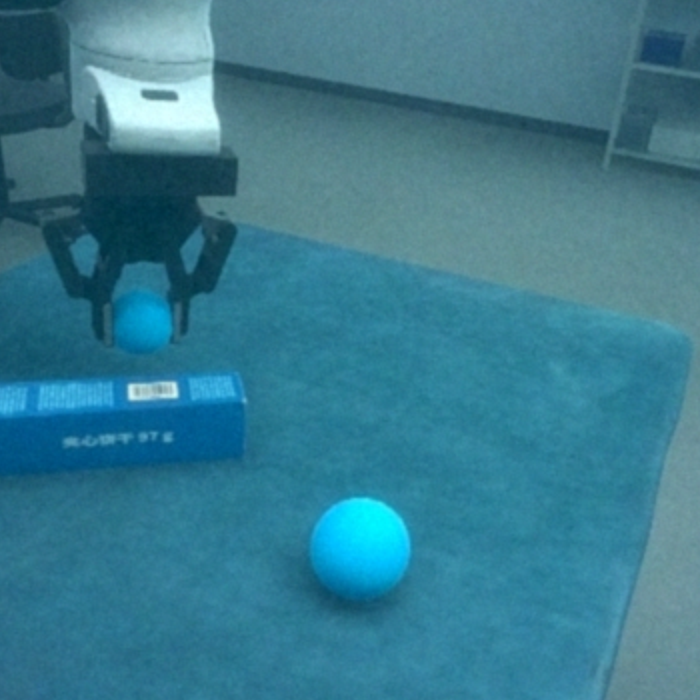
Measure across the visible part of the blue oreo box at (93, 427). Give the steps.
Actual span: about 6.7 cm
Edges: (90, 378), (97, 469)
Span in pixels = sqrt((97 - 90)^2 + (469 - 378)^2) = 91 px
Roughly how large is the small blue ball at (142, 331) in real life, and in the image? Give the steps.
Actual span: about 4.9 cm
Edges: (141, 290), (144, 355)
Span in pixels = sqrt((144 - 141)^2 + (355 - 290)^2) = 65 px
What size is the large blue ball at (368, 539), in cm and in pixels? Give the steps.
Actual span: about 6.1 cm
Edges: (324, 584), (395, 513)
Span in pixels = sqrt((395 - 324)^2 + (584 - 513)^2) = 100 px
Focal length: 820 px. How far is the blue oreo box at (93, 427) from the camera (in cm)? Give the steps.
Distance = focal length * actual span / span in pixels = 820 * 6.7 / 91 = 60.4 cm
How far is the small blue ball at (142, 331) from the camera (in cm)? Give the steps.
Distance = focal length * actual span / span in pixels = 820 * 4.9 / 65 = 61.8 cm
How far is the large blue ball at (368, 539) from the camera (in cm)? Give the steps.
Distance = focal length * actual span / span in pixels = 820 * 6.1 / 100 = 50.0 cm
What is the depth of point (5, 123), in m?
2.25
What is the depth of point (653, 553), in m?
1.67
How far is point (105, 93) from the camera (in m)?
0.48
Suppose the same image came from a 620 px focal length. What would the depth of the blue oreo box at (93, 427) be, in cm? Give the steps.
Distance = focal length * actual span / span in pixels = 620 * 6.7 / 91 = 45.6 cm
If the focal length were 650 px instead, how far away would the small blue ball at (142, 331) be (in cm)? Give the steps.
Distance = focal length * actual span / span in pixels = 650 * 4.9 / 65 = 49.0 cm
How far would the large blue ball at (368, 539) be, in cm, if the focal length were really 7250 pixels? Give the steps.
Distance = focal length * actual span / span in pixels = 7250 * 6.1 / 100 = 442.2 cm
